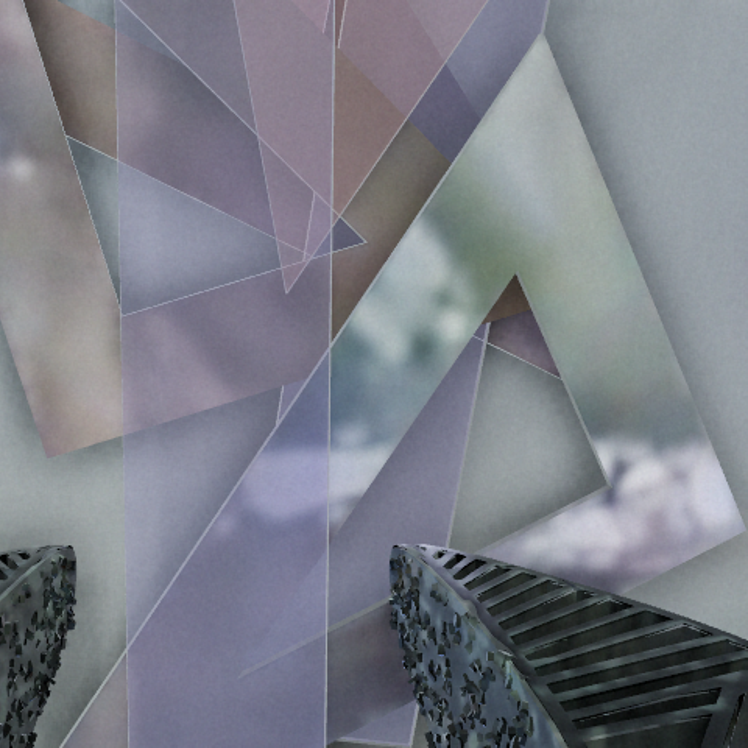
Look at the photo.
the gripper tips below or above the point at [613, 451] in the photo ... below
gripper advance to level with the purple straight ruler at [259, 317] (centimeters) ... 0.8
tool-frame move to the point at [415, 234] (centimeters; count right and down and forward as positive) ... (+2.5, -4.5, +1.2)
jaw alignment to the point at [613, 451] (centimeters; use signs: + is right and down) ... (+5.4, -1.4)
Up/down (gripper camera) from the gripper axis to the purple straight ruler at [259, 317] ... up
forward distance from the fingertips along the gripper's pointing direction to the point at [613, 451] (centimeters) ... 1.3
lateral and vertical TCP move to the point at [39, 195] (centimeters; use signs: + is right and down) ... (-2.6, -5.0)
